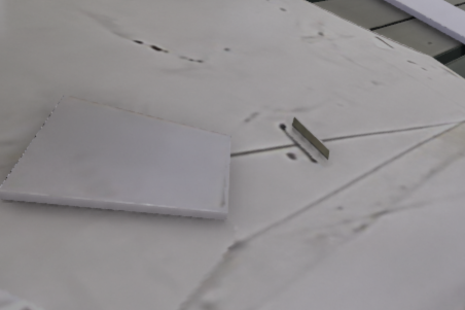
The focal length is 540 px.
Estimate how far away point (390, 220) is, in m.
0.16
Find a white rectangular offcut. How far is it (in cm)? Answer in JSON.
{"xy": [97, 168], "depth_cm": 13.7}
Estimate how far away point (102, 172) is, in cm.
13.6
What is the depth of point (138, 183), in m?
0.14
